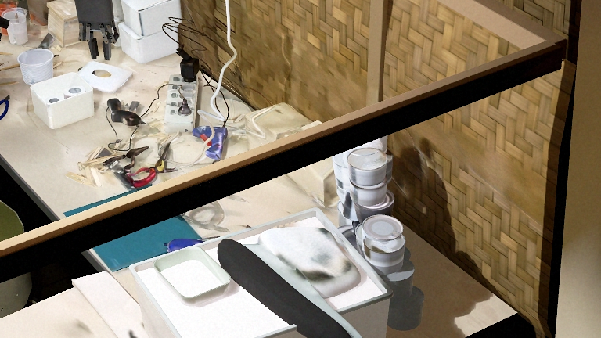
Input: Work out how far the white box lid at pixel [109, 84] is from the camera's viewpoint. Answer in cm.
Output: 378 cm.
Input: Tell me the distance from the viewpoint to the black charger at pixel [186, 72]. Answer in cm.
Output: 373 cm.
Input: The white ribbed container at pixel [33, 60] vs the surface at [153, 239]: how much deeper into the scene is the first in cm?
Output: 66 cm.
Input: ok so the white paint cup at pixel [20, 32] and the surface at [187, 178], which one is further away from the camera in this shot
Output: The white paint cup at pixel [20, 32].
